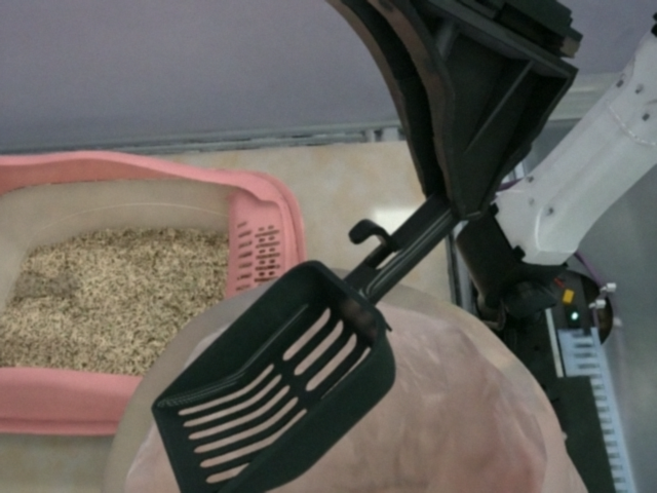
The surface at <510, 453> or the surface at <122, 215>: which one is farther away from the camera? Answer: the surface at <122, 215>
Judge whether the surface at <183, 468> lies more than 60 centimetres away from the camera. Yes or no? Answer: no
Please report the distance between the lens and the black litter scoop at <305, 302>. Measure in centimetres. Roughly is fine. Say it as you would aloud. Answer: thirty-eight centimetres
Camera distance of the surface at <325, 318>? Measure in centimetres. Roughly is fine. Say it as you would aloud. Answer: forty-six centimetres
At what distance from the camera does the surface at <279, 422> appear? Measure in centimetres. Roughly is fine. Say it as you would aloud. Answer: thirty-three centimetres
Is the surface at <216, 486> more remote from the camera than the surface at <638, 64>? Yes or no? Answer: no
